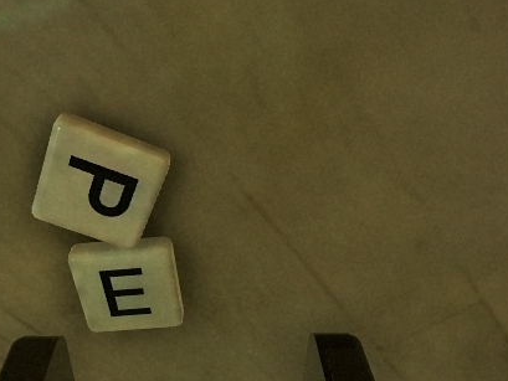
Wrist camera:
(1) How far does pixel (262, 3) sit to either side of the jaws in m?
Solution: 0.011 m to the right
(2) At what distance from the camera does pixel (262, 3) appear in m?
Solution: 0.075 m
